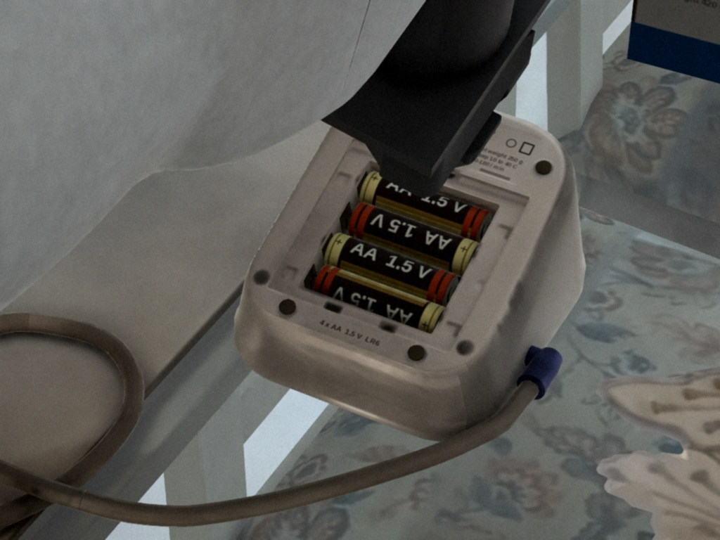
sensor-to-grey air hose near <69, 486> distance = 733 mm
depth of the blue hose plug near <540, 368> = 787 mm
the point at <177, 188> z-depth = 893 mm
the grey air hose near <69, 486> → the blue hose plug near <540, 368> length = 176 mm
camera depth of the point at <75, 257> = 854 mm
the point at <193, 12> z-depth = 446 mm
